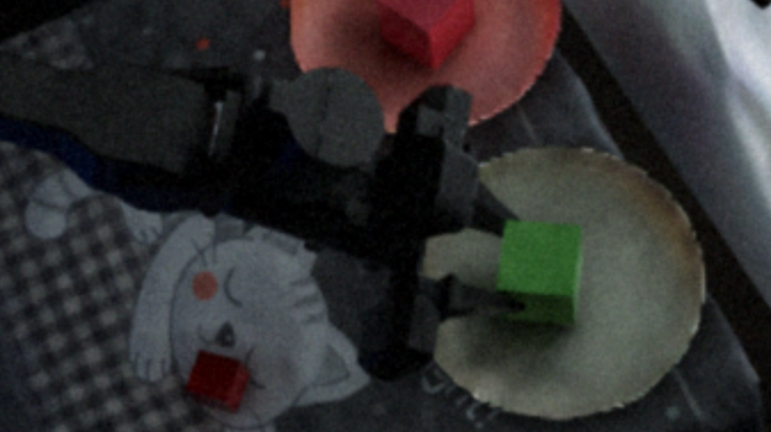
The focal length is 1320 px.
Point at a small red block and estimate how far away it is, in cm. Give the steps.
Location: (204, 380)
Endpoints: (190, 372), (244, 390)
Apparent size = sqrt((244 - 190)^2 + (390 - 372)^2) = 57 px
Real size ≈ 3.8 cm
Distance from the camera = focal length * real size / apparent size = 1320 * 3.8 / 57 = 88.0 cm
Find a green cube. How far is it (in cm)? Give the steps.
Location: (550, 273)
Endpoints: (535, 321), (544, 222)
Apparent size = sqrt((544 - 535)^2 + (321 - 222)^2) = 99 px
Real size ≈ 6.8 cm
Distance from the camera = focal length * real size / apparent size = 1320 * 6.8 / 99 = 90.7 cm
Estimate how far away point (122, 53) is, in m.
0.986
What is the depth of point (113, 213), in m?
0.945
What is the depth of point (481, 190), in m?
0.847
